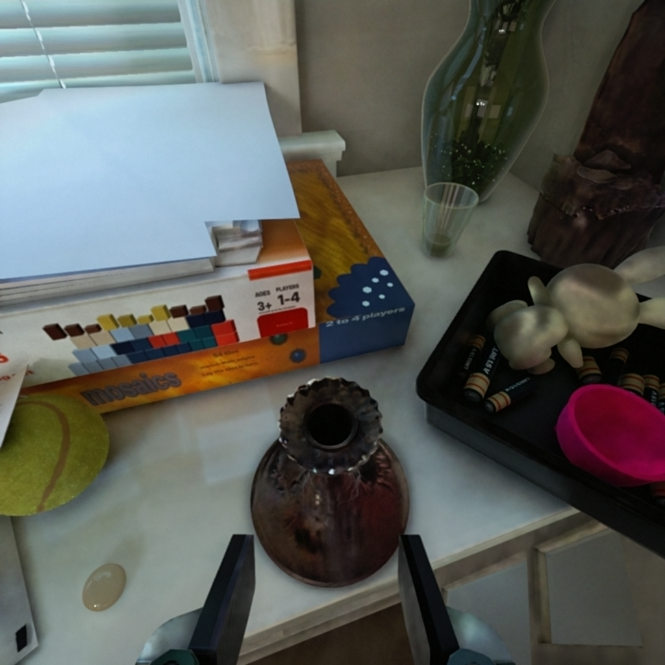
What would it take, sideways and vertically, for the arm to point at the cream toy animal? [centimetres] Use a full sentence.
Aiming the tool tip at the cream toy animal without moving forward requires 16.5 centimetres right and 7.9 centimetres up.
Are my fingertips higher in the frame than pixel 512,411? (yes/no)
No.
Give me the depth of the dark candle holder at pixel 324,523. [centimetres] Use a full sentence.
In camera coordinates, the dark candle holder has a depth of 18.1 centimetres.
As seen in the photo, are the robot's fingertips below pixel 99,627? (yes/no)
No.
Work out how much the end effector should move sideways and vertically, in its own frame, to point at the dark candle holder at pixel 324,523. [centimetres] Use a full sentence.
The in-plane displacement from the gripper axis to the dark candle holder at pixel 324,523 amounts to 0.2 centimetres left and 3.3 centimetres down.
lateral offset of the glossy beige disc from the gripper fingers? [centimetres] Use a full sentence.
The TCP must translate sideways to align with the glossy beige disc, by 11.4 centimetres left.
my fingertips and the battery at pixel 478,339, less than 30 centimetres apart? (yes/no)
Yes
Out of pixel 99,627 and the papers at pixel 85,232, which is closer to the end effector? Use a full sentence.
Of pixel 99,627 and the papers, the one closer to the gripper's fingertips is pixel 99,627.
